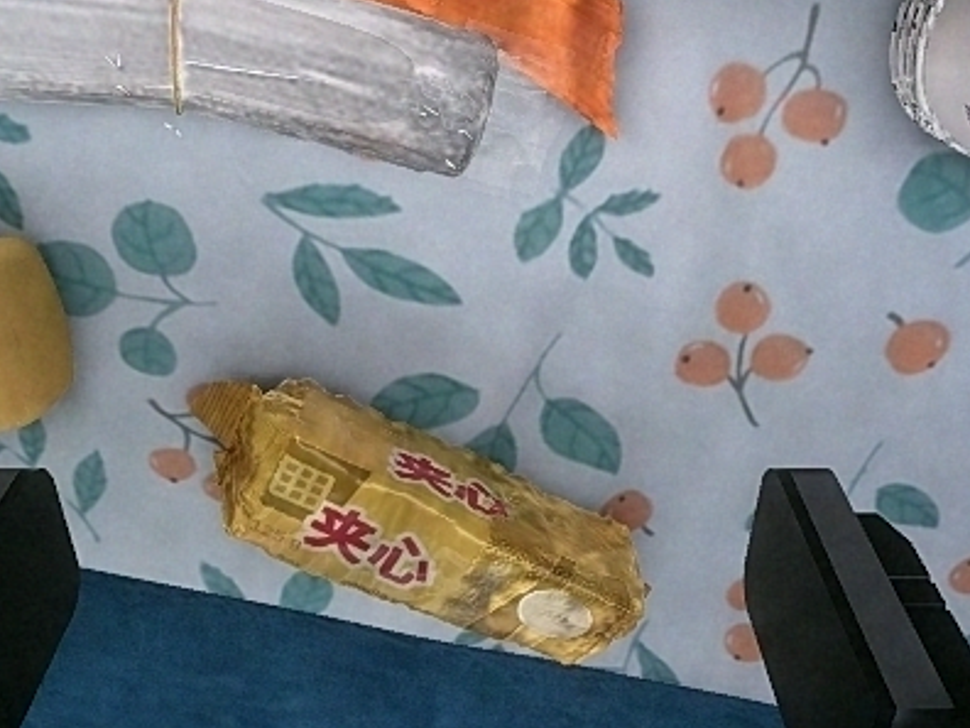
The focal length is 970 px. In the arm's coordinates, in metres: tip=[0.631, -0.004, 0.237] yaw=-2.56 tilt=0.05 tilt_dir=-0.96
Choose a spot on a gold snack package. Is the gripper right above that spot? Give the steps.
Gold snack package: pixel (334, 459)
Where the gripper would land: (447, 120)
Error right in the picture ~ -0.042 m
Error up in the picture ~ -0.121 m
Picture right, in the arm's axes = (cos(yaw), sin(yaw)) = (cos(-2.56), sin(-2.56)) = (-0.836, -0.549)
Picture up, in the arm's axes = (-sin(yaw), cos(yaw)) = (0.549, -0.836)
Move = error right * picture right + error up * picture up = -0.042 * (-0.836, -0.549) + (-0.121) * (0.549, -0.836) = (-0.031, 0.124) m
New position = tip + move = (0.631, -0.004) + (-0.031, 0.124) = (0.600, 0.120) m
Distance to move = sqrt((-0.031)**2 + 0.124**2) = 0.128 m
Lined up (within 0.02 m)? 0.128 >= 0.02, so no
